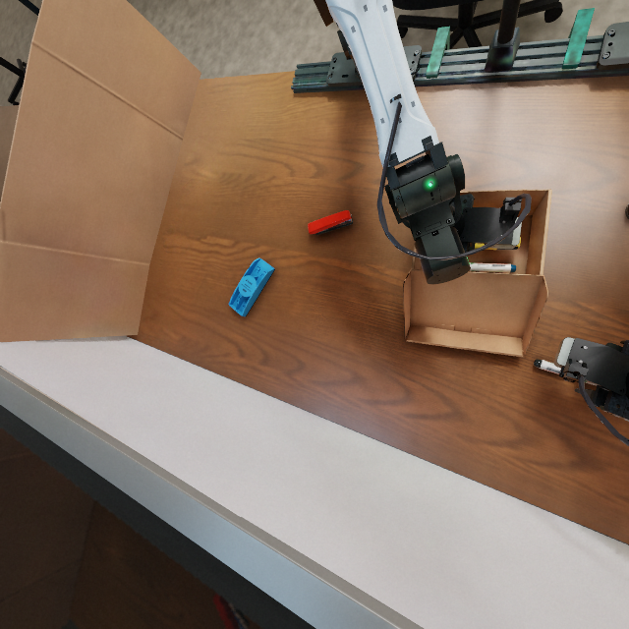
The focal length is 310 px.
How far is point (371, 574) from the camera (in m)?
0.298
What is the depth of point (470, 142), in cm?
61.8
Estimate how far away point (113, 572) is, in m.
0.276
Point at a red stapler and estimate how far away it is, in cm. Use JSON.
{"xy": [339, 221], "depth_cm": 67.4}
